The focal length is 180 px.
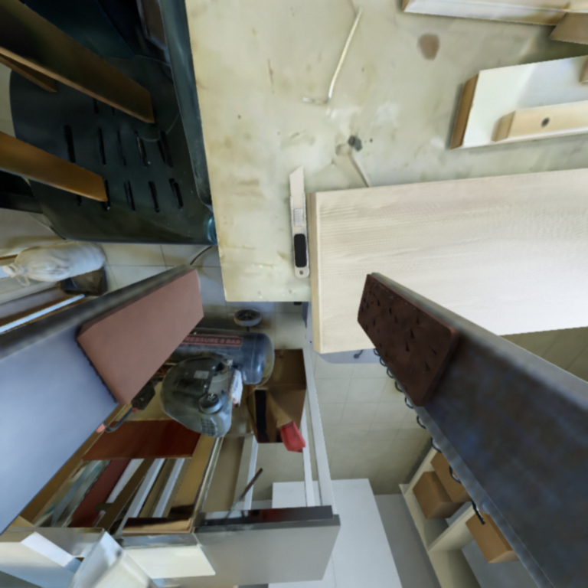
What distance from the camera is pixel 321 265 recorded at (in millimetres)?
276

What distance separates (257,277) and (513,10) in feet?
1.320

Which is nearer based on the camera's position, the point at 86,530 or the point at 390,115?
the point at 390,115

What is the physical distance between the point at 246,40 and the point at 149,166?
354mm

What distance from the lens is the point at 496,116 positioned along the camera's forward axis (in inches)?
8.37

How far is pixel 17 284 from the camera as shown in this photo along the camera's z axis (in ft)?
2.802

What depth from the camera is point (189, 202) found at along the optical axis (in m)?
0.428

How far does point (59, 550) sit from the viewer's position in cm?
43.7

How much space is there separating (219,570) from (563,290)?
4.713ft

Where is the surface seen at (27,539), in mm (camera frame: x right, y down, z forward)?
(-563, 519, 382)

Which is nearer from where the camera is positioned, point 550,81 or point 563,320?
point 550,81

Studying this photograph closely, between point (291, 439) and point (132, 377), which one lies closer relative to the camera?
point (132, 377)

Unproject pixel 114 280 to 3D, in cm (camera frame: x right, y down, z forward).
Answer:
(-107.3, -8.0, 107.8)

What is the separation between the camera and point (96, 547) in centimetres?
48.4

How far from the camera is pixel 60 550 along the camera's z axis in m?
0.440

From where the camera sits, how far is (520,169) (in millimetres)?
253

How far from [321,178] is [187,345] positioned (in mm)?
986
